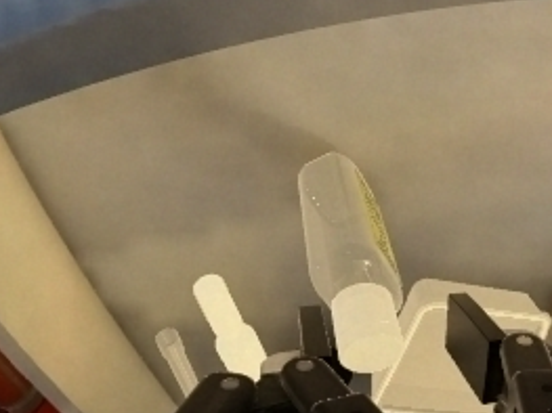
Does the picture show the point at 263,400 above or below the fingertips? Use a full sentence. In the picture, the point at 263,400 is below the fingertips.
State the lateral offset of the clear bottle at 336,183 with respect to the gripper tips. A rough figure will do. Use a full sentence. The left-right offset of the clear bottle at 336,183 with respect to the end effector is 1 centimetre left.
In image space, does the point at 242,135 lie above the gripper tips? Yes.
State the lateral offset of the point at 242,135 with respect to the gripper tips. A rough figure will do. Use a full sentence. The left-right offset of the point at 242,135 with respect to the end effector is 5 centimetres left.
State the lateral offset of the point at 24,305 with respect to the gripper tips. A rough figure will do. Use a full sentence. The left-right offset of the point at 24,305 with respect to the end effector is 15 centimetres left.
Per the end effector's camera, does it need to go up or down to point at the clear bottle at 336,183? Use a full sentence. As shown by the wrist cam, the gripper reaches the clear bottle at 336,183 in aim by moving up.
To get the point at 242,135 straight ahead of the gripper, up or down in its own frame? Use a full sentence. For pointing at the point at 242,135, the required vertical shift in the tool frame is up.
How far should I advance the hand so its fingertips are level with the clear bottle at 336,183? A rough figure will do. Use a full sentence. Along the tool axis, the clear bottle at 336,183 sits beyond the tool tip by 5 centimetres.
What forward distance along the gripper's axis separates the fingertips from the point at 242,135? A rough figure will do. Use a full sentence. Along the tool axis, the point at 242,135 sits beyond the tool tip by 7 centimetres.
